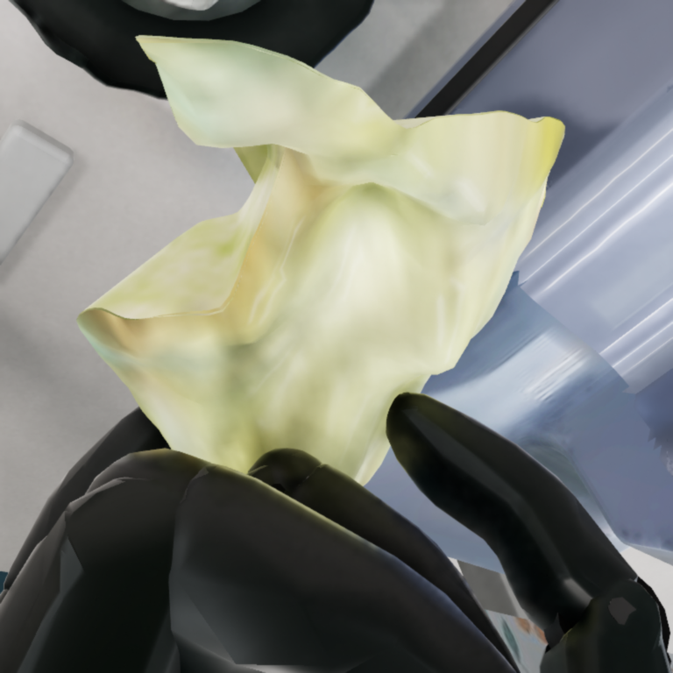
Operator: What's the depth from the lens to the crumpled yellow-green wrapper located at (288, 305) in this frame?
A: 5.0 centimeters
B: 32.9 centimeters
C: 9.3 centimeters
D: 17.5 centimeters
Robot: C
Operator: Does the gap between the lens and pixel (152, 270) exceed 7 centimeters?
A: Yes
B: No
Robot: A
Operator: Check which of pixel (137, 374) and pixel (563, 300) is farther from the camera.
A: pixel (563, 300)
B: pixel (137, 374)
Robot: A
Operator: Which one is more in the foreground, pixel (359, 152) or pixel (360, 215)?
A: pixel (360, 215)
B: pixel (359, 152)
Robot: B
